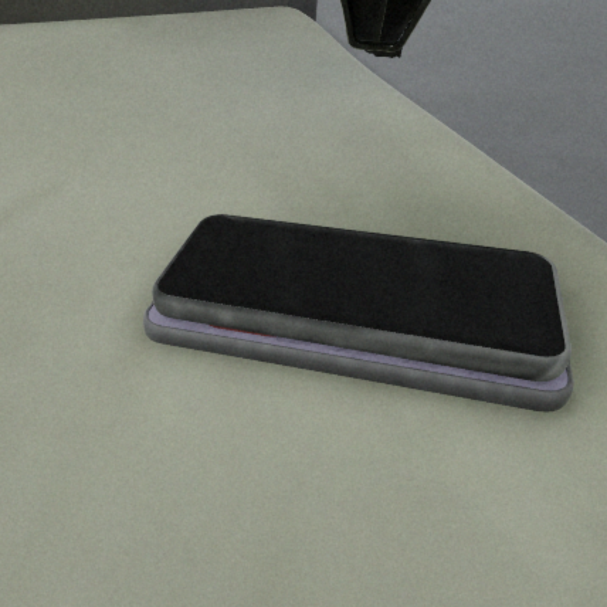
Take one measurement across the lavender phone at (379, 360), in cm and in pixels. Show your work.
Physical size ~ 15.7 cm
Endpoints: (143, 327), (572, 388)
Apparent size = sqrt((572 - 143)**2 + (388 - 327)**2) = 433 px
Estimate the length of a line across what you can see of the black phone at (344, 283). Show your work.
Physical size ~ 15.5 cm
Endpoints: (174, 254), (567, 322)
Apparent size = sqrt((567 - 174)**2 + (322 - 254)**2) = 399 px
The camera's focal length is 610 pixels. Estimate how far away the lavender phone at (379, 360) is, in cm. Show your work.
Distance from the camera = focal length * physical size / apparent size = 610 * 15.7 / 433 = 22.1 cm
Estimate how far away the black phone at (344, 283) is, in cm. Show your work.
Distance from the camera = focal length * physical size / apparent size = 610 * 15.5 / 399 = 23.7 cm
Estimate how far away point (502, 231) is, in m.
0.311
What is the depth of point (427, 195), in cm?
34.8
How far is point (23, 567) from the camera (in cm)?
17.0
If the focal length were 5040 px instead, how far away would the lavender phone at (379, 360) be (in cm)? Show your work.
Distance from the camera = focal length * physical size / apparent size = 5040 * 15.7 / 433 = 182.7 cm
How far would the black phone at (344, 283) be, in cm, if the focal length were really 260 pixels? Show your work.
Distance from the camera = focal length * physical size / apparent size = 260 * 15.5 / 399 = 10.1 cm
